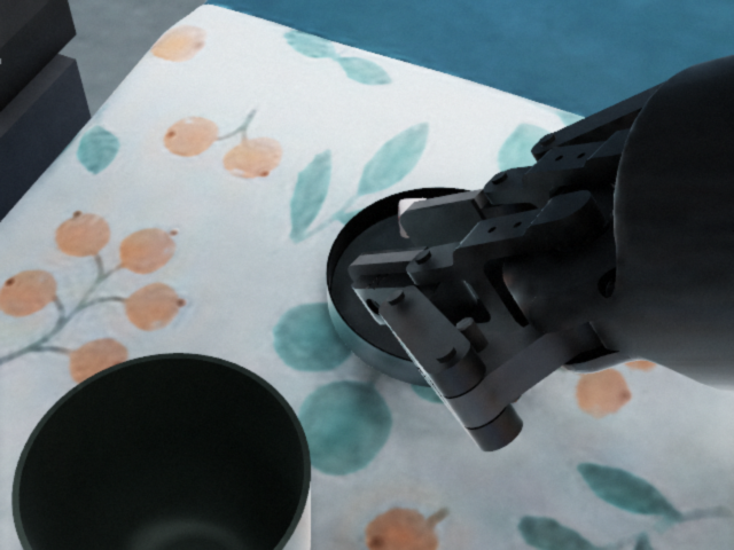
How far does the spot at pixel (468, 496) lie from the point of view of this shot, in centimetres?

36.6

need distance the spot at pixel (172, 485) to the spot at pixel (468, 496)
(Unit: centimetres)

9.5

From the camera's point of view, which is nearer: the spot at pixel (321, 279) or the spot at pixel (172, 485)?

spot at pixel (172, 485)

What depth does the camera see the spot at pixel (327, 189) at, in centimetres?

45.3

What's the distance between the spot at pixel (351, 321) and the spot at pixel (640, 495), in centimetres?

11.6

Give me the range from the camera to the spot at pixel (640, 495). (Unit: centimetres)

36.6

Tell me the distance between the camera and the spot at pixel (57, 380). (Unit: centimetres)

39.4

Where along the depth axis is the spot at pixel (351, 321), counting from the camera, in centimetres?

40.7

